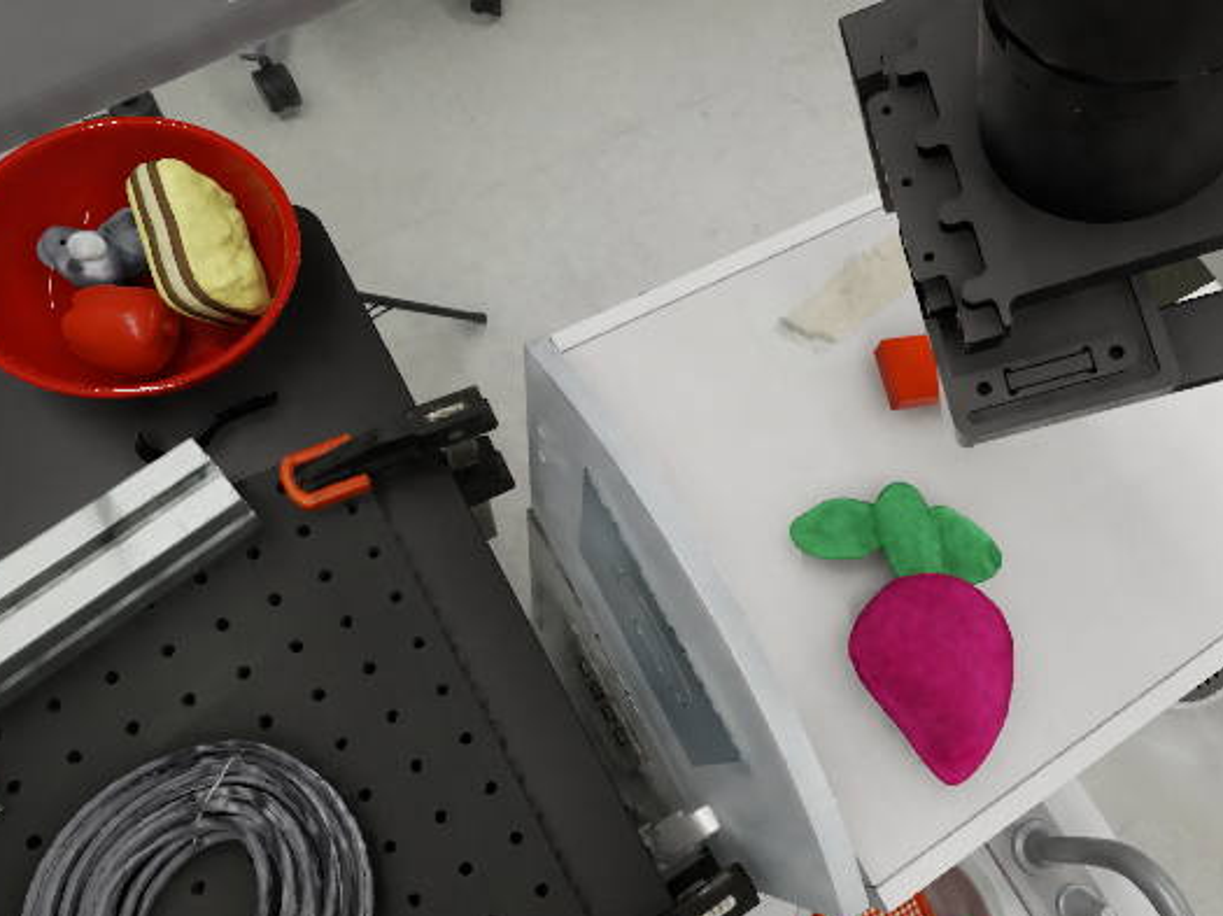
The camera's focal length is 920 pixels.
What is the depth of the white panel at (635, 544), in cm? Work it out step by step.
True span ≈ 25.3 cm
Endpoints: (558, 350), (778, 899)
Span in pixels = √((778 − 558)² + (899 − 350)²) = 591 px
Depth = focal length × true span ÷ span in pixels = 920 × 25.3 ÷ 591 = 39.4 cm
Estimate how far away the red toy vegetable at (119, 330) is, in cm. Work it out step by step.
True span ≈ 4.3 cm
Endpoints: (112, 370), (128, 286)
Span in pixels = √((128 − 112)² + (370 − 286)²) = 86 px
Depth = focal length × true span ÷ span in pixels = 920 × 4.3 ÷ 86 = 46.0 cm
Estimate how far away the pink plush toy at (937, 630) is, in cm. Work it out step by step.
True span ≈ 9.8 cm
Endpoints: (875, 503), (993, 745)
Span in pixels = √((993 − 875)² + (745 − 503)²) = 269 px
Depth = focal length × true span ÷ span in pixels = 920 × 9.8 ÷ 269 = 33.5 cm
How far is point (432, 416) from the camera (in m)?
0.449
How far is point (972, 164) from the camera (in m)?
0.212
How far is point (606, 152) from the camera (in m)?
1.423
